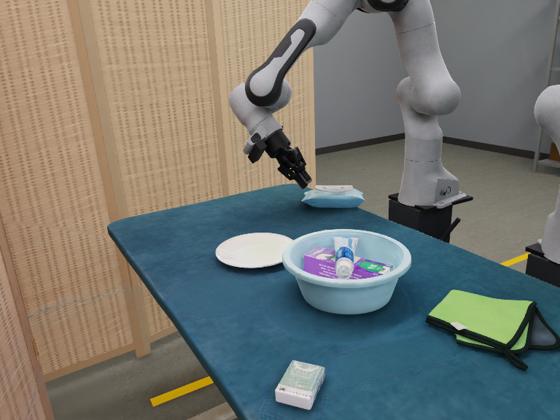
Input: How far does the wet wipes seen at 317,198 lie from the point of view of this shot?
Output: I'd estimate 144.7 cm.
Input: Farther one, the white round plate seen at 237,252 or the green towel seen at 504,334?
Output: The white round plate, it's more distant.
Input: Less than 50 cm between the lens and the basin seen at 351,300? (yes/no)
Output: No
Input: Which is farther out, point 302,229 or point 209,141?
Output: Point 209,141 is farther.
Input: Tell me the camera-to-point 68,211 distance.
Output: 167.7 cm from the camera.
